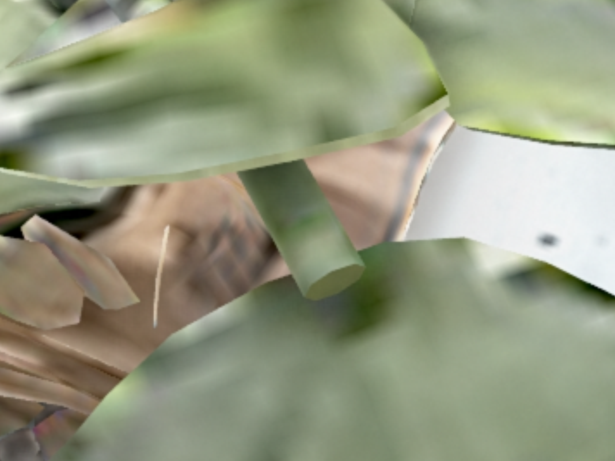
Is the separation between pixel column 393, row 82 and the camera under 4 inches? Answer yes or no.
Yes

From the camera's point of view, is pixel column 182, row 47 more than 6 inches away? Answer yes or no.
No

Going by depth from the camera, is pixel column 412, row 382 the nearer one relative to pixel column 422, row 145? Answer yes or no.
Yes

